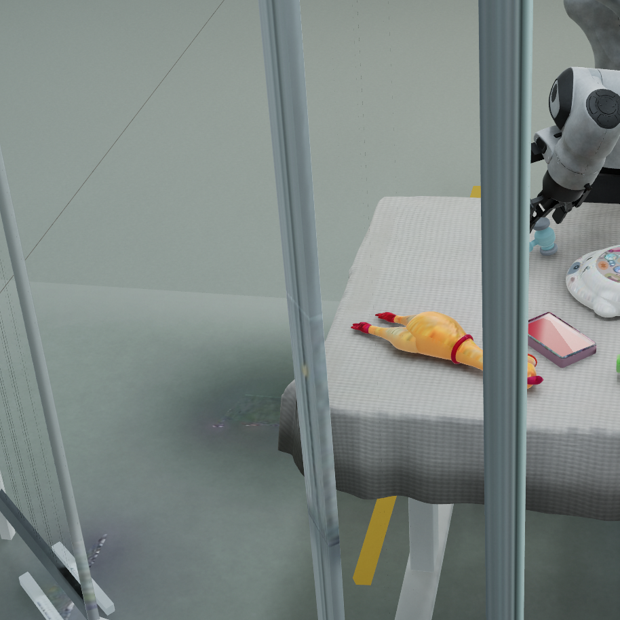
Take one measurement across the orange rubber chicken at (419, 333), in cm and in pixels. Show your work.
Physical span ≈ 7.3 cm
Opposite edges: (415, 352), (426, 311)
Span in the image = √((426 − 415)² + (352 − 311)²) = 42 px
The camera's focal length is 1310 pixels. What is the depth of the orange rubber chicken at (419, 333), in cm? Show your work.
Distance = focal length × physical span ÷ span in the image = 1310 × 7.3 ÷ 42 = 227.7 cm
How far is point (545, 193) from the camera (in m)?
2.34
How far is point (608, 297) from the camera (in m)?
2.28
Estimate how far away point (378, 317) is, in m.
2.33
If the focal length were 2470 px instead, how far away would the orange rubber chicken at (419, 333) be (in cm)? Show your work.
Distance = focal length × physical span ÷ span in the image = 2470 × 7.3 ÷ 42 = 429.3 cm
